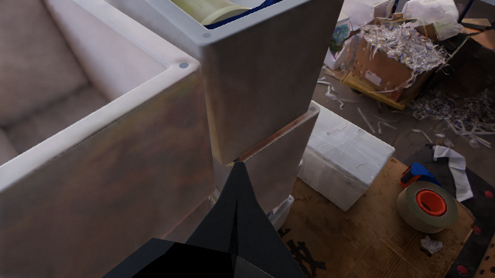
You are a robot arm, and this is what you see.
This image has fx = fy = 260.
- the spot at <114, 40> along-axis offset from the fingertips (m): 0.09
- the spot at <13, 24> along-axis offset from the fingertips (m): 0.18
- the spot at <53, 63> along-axis offset from the fingertips (m): 0.19
